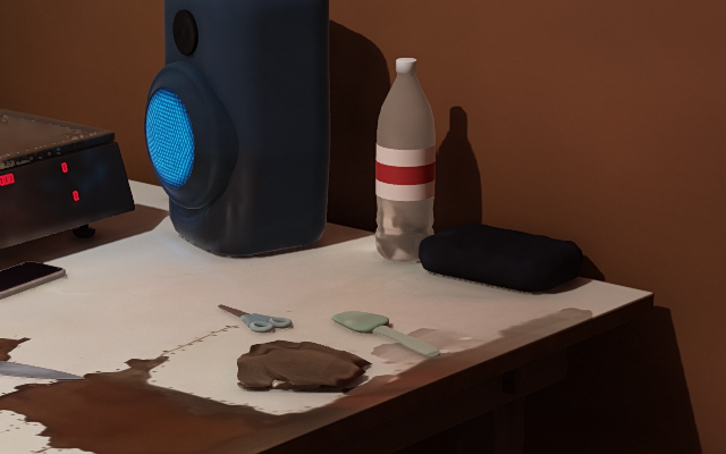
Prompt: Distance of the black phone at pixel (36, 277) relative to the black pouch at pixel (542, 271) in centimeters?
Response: Around 72 centimeters.

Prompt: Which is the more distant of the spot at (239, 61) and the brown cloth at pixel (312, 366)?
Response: The spot at (239, 61) is more distant.

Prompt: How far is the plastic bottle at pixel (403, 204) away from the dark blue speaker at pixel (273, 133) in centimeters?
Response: Roughly 22 centimeters.

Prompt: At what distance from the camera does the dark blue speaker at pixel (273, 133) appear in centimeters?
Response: Around 334 centimeters.

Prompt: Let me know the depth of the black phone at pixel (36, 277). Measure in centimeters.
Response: That's 325 centimeters.

